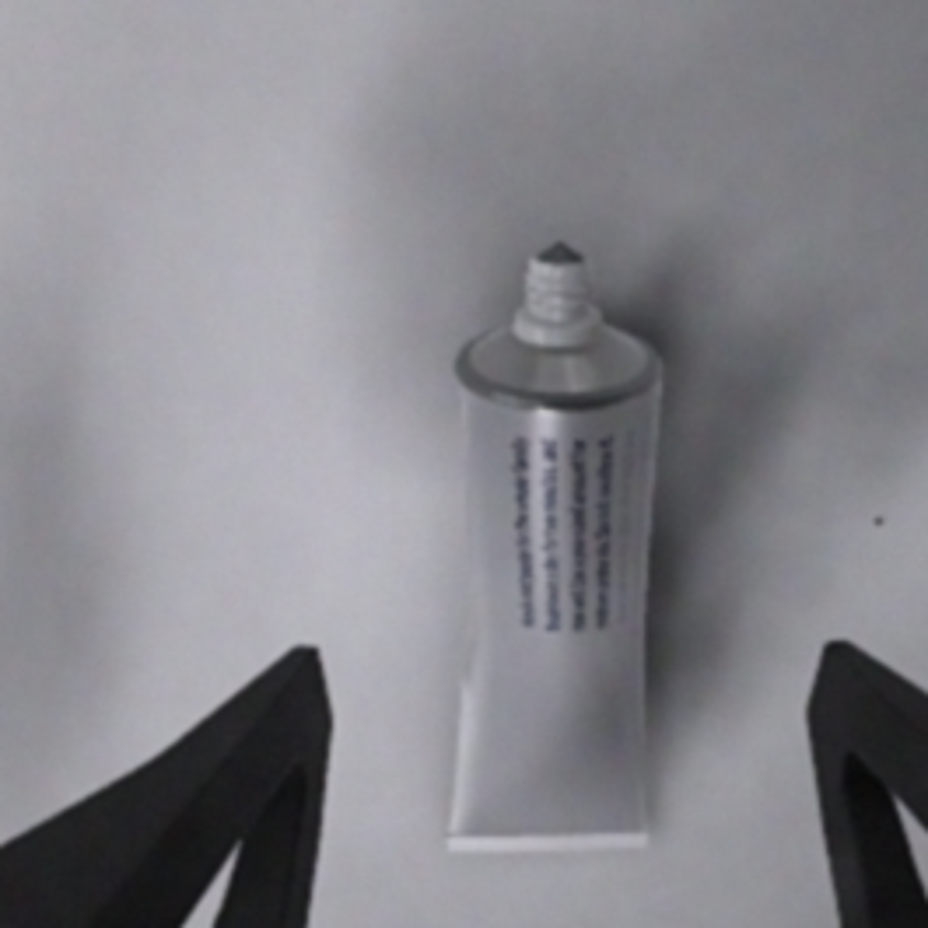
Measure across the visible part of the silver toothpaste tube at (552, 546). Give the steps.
Real span ≈ 3.1 cm
Opposite edges: (466, 545), (647, 548)
Span in the image = √((647 − 466)² + (548 − 545)²) = 181 px
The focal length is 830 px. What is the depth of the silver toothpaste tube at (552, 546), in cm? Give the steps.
Depth = focal length × real span ÷ span in the image = 830 × 3.1 ÷ 181 = 14.2 cm
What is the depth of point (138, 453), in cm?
16.3
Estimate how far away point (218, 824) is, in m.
0.066
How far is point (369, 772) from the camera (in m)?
0.197
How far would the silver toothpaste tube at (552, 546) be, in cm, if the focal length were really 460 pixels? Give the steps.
Depth = focal length × real span ÷ span in the image = 460 × 3.1 ÷ 181 = 7.9 cm
